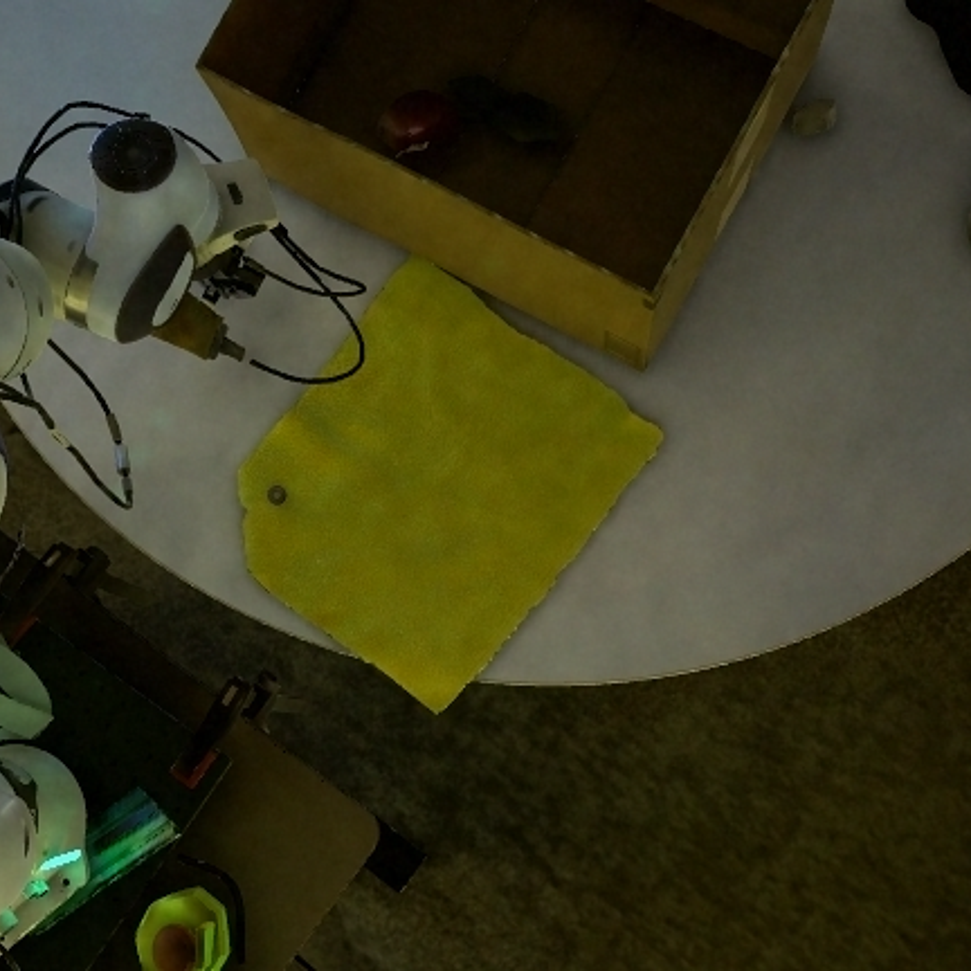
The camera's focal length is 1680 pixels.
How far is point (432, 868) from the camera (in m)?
2.326
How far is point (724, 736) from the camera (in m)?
2.325
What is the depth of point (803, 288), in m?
1.688
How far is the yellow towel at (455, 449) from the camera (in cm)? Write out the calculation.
Actual span ≈ 36.0 cm
Endpoints: (319, 629), (538, 342)
Apparent span = sqrt((538 - 319)^2 + (629 - 342)^2) = 361 px
Depth = focal length * actual span / apparent span = 1680 * 36.0 / 361 = 167.5 cm
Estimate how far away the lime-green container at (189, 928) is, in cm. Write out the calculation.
Actual span ≈ 8.1 cm
Endpoints: (139, 928), (229, 928)
Apparent span = 229 - 139 = 90 px
Depth = focal length * actual span / apparent span = 1680 * 8.1 / 90 = 151.2 cm
